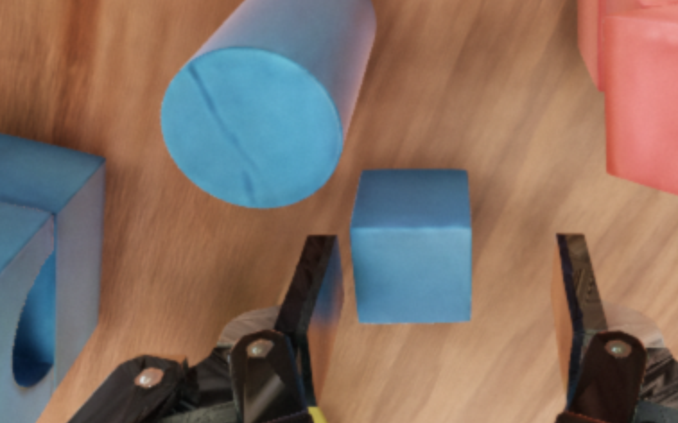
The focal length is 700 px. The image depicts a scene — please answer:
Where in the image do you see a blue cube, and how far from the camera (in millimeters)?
(418, 208), 171 millimeters

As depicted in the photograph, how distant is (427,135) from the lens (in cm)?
18.3

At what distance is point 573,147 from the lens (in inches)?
7.05

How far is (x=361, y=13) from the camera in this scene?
0.498 feet

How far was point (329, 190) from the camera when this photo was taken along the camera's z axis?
19.6cm

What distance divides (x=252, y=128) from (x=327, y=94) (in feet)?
0.046

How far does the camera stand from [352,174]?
19.3 cm

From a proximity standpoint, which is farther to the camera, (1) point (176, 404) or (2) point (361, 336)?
(2) point (361, 336)

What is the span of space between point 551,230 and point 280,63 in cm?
11.1

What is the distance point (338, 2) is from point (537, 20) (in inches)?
2.03

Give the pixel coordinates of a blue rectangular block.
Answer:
(74, 205)

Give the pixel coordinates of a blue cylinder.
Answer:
(291, 120)

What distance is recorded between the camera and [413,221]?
0.166 metres

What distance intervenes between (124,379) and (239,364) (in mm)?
20

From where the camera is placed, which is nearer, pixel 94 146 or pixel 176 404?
pixel 176 404

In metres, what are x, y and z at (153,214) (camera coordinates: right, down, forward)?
(-0.050, 0.000, 0.208)

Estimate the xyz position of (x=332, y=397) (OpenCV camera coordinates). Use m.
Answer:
(-0.001, 0.061, 0.239)

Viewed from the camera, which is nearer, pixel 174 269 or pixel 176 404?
pixel 176 404

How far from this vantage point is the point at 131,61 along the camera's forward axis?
18.4cm

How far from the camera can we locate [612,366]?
12.4cm
